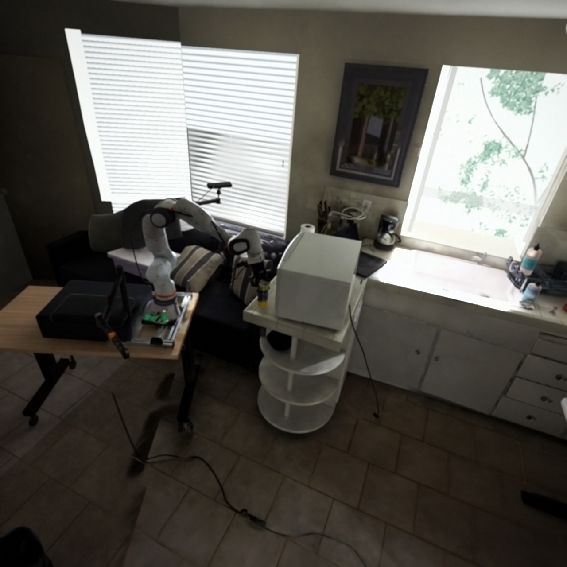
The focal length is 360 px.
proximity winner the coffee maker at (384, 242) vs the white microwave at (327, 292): white microwave
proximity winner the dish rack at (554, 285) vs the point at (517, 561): point at (517, 561)
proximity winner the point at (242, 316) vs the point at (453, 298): point at (453, 298)
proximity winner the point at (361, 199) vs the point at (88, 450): point at (88, 450)
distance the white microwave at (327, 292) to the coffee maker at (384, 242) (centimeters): 116
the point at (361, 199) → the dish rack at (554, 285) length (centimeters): 144
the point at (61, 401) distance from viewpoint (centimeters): 250
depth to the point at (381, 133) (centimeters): 253
